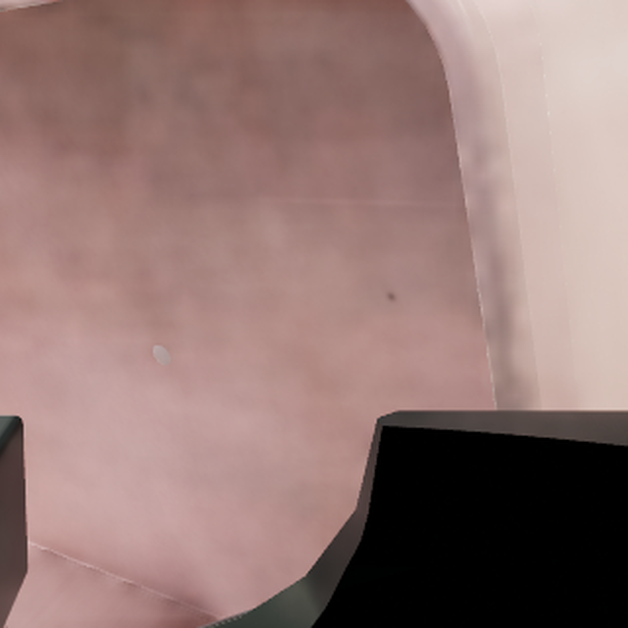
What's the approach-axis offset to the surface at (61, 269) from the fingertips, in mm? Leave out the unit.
175
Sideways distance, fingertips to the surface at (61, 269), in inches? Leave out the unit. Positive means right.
-2.3
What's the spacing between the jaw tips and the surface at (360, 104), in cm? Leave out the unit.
10.2
